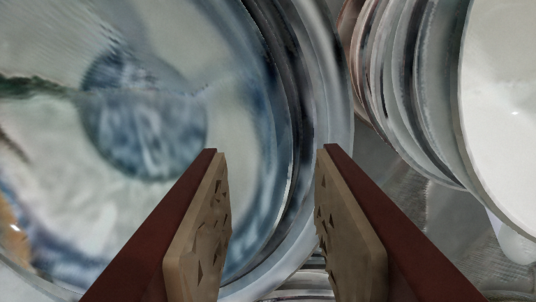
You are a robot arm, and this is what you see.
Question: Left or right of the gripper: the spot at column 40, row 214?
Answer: left

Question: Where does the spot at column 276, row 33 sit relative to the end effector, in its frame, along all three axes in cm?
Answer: right: 0cm, then up: 4cm, then forward: 5cm

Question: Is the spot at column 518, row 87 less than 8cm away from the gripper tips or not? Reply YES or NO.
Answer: NO

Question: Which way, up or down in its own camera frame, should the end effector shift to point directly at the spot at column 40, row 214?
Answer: down

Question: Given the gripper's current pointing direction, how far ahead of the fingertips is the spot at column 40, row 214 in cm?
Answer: 6cm

